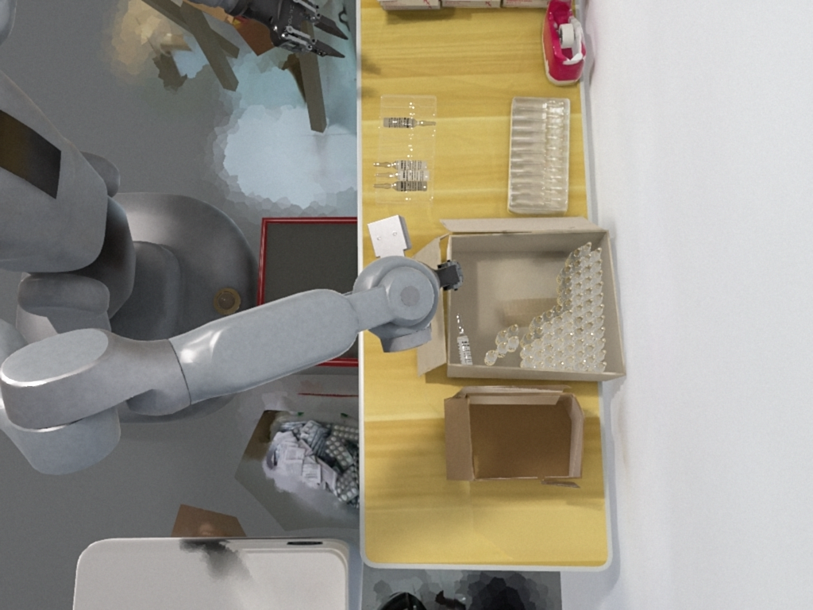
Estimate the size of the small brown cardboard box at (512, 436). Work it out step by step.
Actual size ≈ 21.0 cm
Opposite edges: (445, 436), (584, 436)
Size in pixels = 584 - 445 = 139 px
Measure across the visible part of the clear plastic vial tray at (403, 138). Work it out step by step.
Actual size ≈ 10.0 cm
Opposite edges: (378, 150), (434, 152)
Size in pixels = √((434 - 378)² + (152 - 150)²) = 56 px
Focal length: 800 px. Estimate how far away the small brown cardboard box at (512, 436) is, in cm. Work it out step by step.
Depth = focal length · actual size / size in pixels = 800 · 21.0 / 139 = 120.9 cm
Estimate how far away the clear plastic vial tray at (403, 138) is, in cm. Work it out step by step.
Depth = focal length · actual size / size in pixels = 800 · 10.0 / 56 = 142.9 cm
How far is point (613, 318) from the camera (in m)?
1.248
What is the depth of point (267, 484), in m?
1.780
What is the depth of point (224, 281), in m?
1.870
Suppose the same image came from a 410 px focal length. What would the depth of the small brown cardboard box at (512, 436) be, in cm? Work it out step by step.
Depth = focal length · actual size / size in pixels = 410 · 21.0 / 139 = 61.9 cm
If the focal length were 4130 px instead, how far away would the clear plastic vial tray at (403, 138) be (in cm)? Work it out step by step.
Depth = focal length · actual size / size in pixels = 4130 · 10.0 / 56 = 737.5 cm
